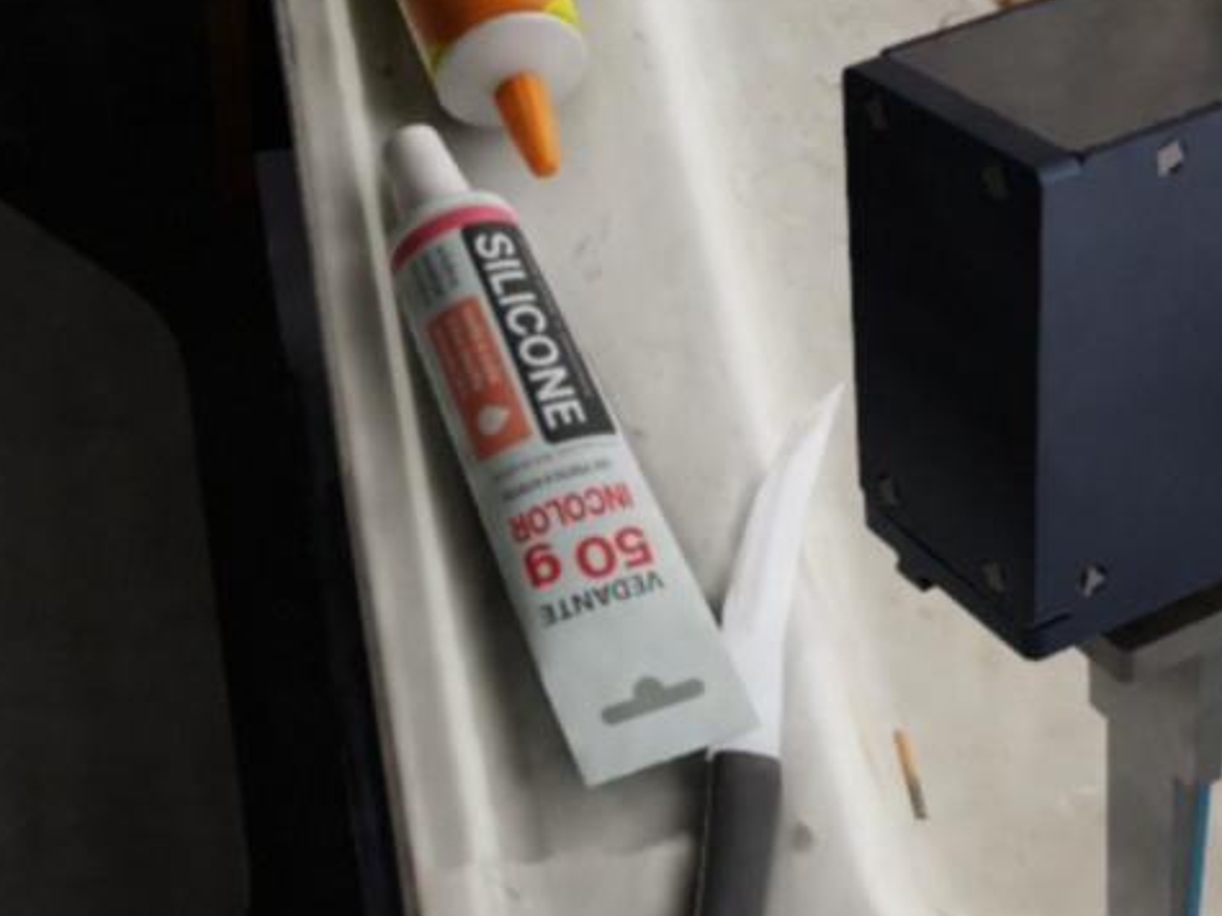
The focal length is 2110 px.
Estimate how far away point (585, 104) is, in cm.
51.0
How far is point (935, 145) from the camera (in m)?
0.262
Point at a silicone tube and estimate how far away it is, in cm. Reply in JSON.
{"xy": [502, 348], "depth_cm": 44.7}
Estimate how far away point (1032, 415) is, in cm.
26.5
